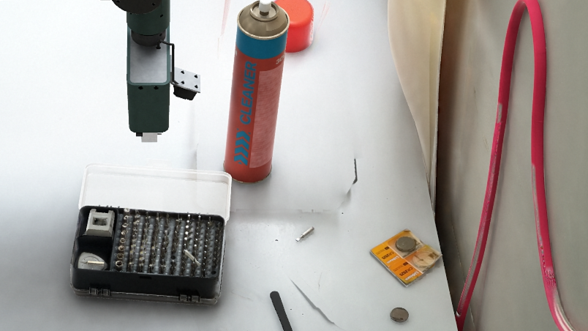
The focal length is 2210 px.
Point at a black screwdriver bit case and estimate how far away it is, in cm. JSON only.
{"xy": [164, 206], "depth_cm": 245.9}
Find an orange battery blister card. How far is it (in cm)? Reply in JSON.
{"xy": [418, 259], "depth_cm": 242.2}
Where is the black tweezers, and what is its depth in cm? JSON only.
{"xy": [279, 305], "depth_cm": 237.5}
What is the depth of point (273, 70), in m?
2.374
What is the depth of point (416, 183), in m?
2.511
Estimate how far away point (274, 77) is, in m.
2.384
